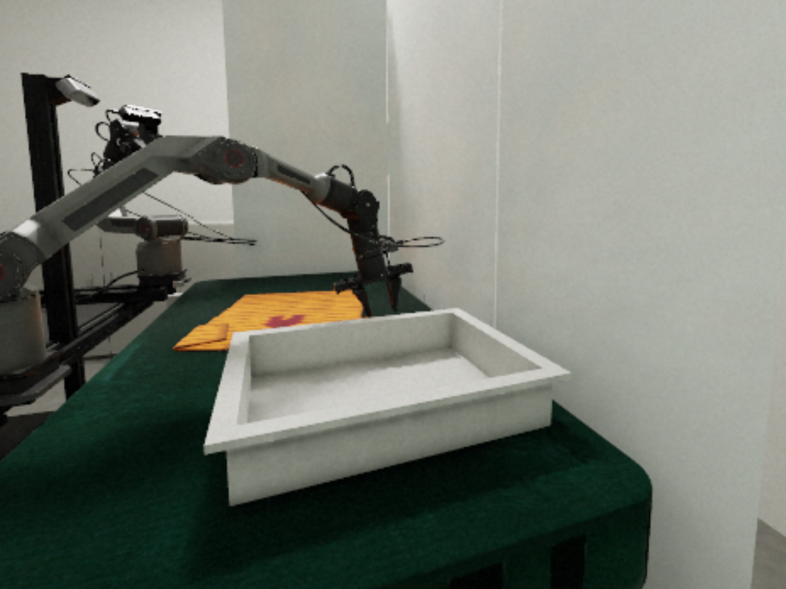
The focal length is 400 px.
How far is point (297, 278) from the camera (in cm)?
134.4
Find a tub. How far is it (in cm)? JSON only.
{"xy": [375, 378], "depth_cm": 58.5}
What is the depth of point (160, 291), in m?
1.005
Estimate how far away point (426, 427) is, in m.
0.409
